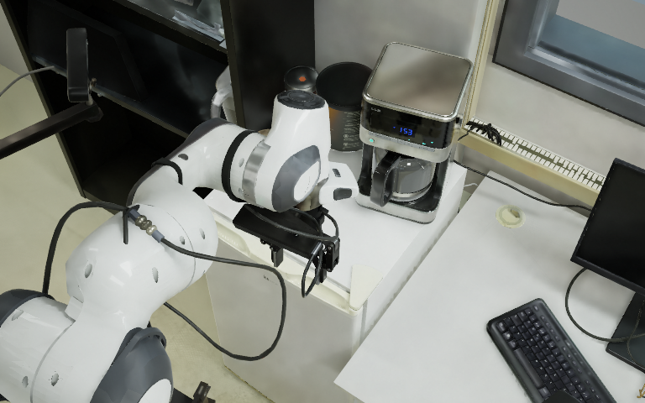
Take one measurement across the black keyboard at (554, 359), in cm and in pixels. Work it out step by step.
True size ≈ 16.2 cm
Endpoints: (520, 384), (576, 345)
Size in the image = √((576 - 520)² + (384 - 345)²) = 68 px
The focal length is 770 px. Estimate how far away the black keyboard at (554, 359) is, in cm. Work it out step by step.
Distance from the camera = focal length × true size / size in the image = 770 × 16.2 / 68 = 183.4 cm
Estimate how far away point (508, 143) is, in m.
1.98
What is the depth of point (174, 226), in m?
0.81
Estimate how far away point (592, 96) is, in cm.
175.7
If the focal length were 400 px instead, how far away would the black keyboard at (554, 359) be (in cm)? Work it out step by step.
Distance from the camera = focal length × true size / size in the image = 400 × 16.2 / 68 = 95.3 cm
